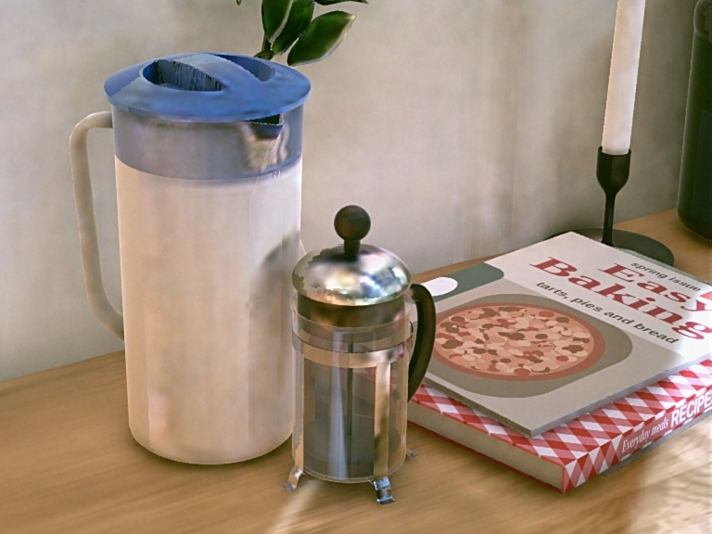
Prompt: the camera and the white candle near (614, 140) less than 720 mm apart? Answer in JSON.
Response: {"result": false}

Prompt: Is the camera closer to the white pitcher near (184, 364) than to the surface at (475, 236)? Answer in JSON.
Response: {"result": true}

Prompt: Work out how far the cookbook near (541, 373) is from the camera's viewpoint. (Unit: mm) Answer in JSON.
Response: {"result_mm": 1214}

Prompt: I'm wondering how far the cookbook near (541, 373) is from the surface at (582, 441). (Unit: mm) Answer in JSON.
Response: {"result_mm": 88}

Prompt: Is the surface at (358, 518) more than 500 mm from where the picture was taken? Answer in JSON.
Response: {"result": true}

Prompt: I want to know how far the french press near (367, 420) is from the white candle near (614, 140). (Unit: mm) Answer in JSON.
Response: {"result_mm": 439}

